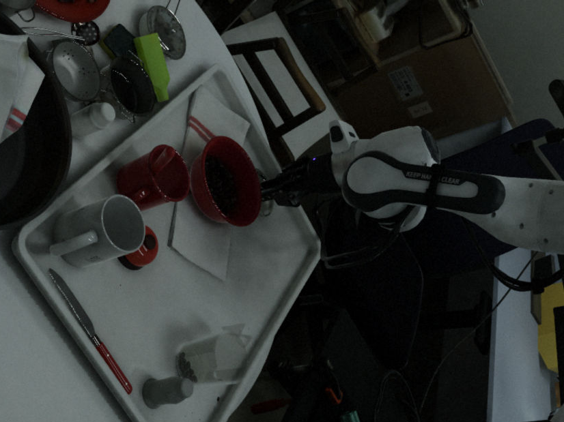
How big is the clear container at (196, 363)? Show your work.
Real span ≈ 10.8 cm
Edge pixels: (177, 357), (247, 353)
Apparent span = √((247 - 177)² + (357 - 353)²) = 70 px
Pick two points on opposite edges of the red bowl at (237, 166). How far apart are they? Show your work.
Real span ≈ 15.6 cm
Edge pixels: (205, 145), (246, 226)
Apparent span = √((246 - 205)² + (226 - 145)²) = 91 px
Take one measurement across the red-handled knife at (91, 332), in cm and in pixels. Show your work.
Real span ≈ 20.5 cm
Edge pixels: (52, 269), (130, 393)
Apparent span = √((130 - 52)² + (393 - 269)²) = 146 px
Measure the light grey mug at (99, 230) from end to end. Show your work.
Real span ≈ 13.4 cm
Edge pixels: (50, 247), (142, 217)
Apparent span = √((142 - 50)² + (247 - 217)²) = 97 px
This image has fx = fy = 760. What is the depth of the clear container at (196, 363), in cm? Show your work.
Distance = focal length × real span / apparent span = 760 × 10.8 / 70 = 117.3 cm
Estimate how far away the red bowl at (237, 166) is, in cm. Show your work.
Distance = focal length × real span / apparent span = 760 × 15.6 / 91 = 130.3 cm
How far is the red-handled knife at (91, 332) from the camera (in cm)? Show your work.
Distance = focal length × real span / apparent span = 760 × 20.5 / 146 = 106.7 cm
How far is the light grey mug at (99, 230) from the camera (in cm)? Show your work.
Distance = focal length × real span / apparent span = 760 × 13.4 / 97 = 105.0 cm
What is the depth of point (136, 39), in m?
1.254
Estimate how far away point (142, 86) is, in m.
1.245
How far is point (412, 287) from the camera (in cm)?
258.9
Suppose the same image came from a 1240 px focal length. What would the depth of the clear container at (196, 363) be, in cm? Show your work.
Distance = focal length × real span / apparent span = 1240 × 10.8 / 70 = 191.3 cm
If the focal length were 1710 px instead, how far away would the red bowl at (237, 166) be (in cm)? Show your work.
Distance = focal length × real span / apparent span = 1710 × 15.6 / 91 = 293.1 cm
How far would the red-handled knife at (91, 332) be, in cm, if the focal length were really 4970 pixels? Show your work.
Distance = focal length × real span / apparent span = 4970 × 20.5 / 146 = 697.8 cm
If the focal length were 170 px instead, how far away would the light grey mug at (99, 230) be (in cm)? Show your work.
Distance = focal length × real span / apparent span = 170 × 13.4 / 97 = 23.5 cm
